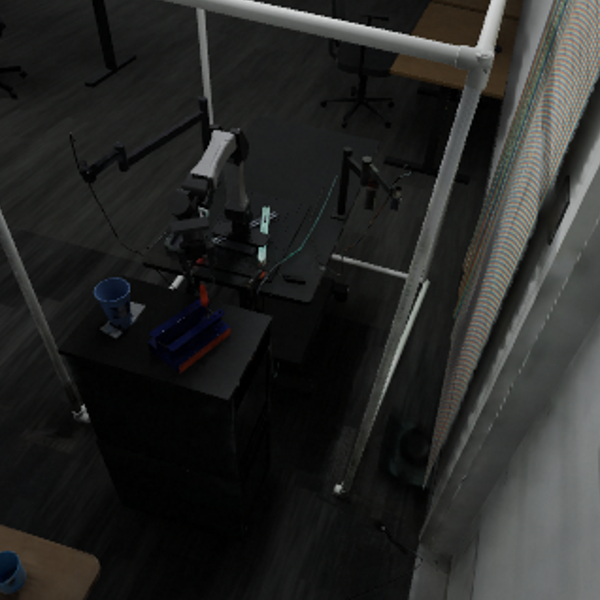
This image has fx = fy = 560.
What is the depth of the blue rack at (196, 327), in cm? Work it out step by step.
Physical span ≈ 21.3 cm
Endpoints: (158, 357), (220, 309)
Span in pixels = √((220 − 158)² + (357 − 309)²) = 78 px
Depth = focal length × physical span / span in pixels = 560 × 21.3 / 78 = 152.9 cm
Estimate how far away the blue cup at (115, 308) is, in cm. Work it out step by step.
Physical span ≈ 14.7 cm
Endpoints: (94, 287), (131, 324)
Span in pixels = √((131 − 94)² + (324 − 287)²) = 52 px
Depth = focal length × physical span / span in pixels = 560 × 14.7 / 52 = 158.3 cm
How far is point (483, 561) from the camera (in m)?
1.657
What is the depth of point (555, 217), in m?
1.275
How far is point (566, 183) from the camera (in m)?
1.256
